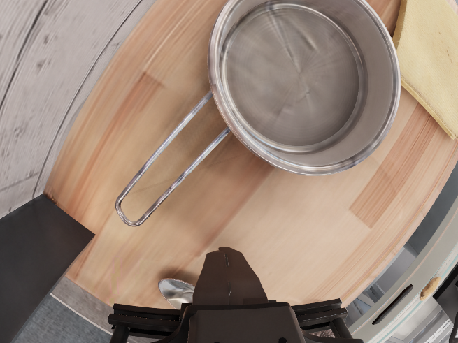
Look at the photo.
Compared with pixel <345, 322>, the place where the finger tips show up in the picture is higher.
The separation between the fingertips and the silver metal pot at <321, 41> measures 0.137 meters.
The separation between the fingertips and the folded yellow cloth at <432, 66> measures 0.194 meters.
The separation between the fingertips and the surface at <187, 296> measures 0.051 meters.
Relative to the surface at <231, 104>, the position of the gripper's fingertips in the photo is lower.
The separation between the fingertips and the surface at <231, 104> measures 0.088 meters.
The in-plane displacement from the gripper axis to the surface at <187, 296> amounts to 0.025 meters left and 0.040 meters down.
